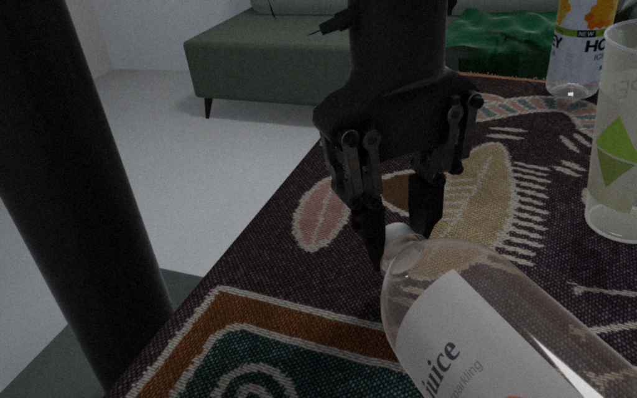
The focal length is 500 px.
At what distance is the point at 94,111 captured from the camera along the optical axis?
52.1 centimetres

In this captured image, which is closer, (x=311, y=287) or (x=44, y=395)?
(x=311, y=287)

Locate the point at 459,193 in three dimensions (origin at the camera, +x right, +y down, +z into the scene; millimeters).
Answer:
(128, -5, 459)

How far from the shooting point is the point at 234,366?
319 mm

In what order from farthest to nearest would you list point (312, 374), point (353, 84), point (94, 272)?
point (94, 272) > point (312, 374) > point (353, 84)

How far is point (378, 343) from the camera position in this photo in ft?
1.064

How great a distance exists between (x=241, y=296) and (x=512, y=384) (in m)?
0.214

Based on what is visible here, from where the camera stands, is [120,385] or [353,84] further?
[120,385]

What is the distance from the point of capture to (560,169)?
18.83 inches

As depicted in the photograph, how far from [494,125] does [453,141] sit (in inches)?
11.65

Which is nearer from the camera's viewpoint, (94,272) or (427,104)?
(427,104)

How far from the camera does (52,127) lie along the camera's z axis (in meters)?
0.483

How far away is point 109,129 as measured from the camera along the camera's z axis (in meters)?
0.556

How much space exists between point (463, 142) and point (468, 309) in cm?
10.0

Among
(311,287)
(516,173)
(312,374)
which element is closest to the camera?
(312,374)

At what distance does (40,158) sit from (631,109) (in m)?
0.501

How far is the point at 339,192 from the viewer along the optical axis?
0.962 feet

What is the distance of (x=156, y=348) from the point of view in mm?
338

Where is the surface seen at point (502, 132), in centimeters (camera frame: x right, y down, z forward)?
(19.7, -7.1, 53.9)

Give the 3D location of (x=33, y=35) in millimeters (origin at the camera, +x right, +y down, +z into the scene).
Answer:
(-252, -145, 446)

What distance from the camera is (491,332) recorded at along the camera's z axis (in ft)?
0.740

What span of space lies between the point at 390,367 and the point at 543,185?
247 millimetres

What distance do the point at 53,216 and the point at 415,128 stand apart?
41.6cm
